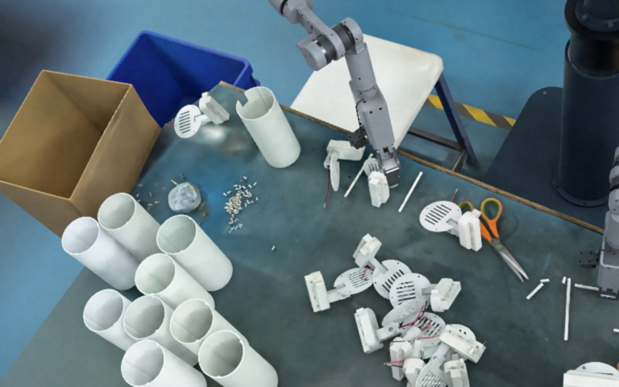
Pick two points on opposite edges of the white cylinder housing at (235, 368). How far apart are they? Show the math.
Actual size ≈ 8.4 cm
Edges: (221, 384), (253, 349)
Apparent size = sqrt((253 - 221)^2 + (384 - 349)^2) = 47 px
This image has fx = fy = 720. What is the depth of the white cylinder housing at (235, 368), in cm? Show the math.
Depth = focal length * actual size / apparent size = 720 * 8.4 / 47 = 128.7 cm
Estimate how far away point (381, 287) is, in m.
1.403
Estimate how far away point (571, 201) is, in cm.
201.8
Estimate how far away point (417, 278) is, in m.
1.371
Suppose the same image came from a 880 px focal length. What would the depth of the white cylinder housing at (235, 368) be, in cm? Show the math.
Depth = focal length * actual size / apparent size = 880 * 8.4 / 47 = 157.3 cm
